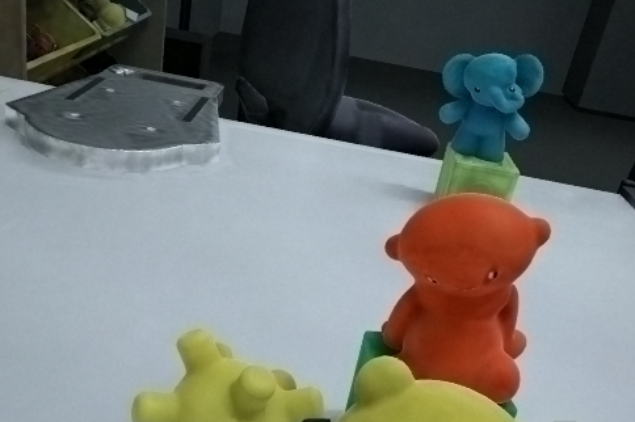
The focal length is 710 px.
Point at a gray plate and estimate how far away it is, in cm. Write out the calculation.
Pixel: (96, 110)
Edges: (5, 111), (218, 124)
Size in pixels = sqrt((218 - 5)^2 + (124 - 111)^2) = 213 px
Real size ≈ 18.8 cm
Distance = focal length * real size / size in pixels = 710 * 18.8 / 213 = 62.7 cm
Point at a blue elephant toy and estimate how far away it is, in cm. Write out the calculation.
Pixel: (492, 80)
Edges: (486, 160), (494, 53)
Size in pixels = sqrt((494 - 486)^2 + (160 - 53)^2) = 107 px
Real size ≈ 8.6 cm
Distance = focal length * real size / size in pixels = 710 * 8.6 / 107 = 57.1 cm
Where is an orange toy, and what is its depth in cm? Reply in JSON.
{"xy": [465, 264], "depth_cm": 26.4}
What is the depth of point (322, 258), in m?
0.506
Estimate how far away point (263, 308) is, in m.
0.432
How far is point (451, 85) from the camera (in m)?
0.591
